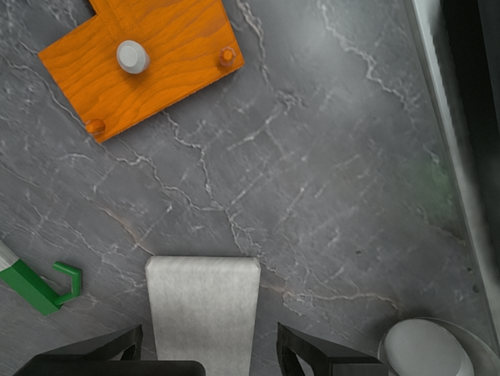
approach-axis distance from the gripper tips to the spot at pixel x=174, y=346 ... 0.009 m
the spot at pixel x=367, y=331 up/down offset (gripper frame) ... 0.011 m down
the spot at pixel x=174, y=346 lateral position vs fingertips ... 0.026 m to the left
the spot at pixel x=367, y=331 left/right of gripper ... Right
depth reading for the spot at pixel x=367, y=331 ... 0.189 m
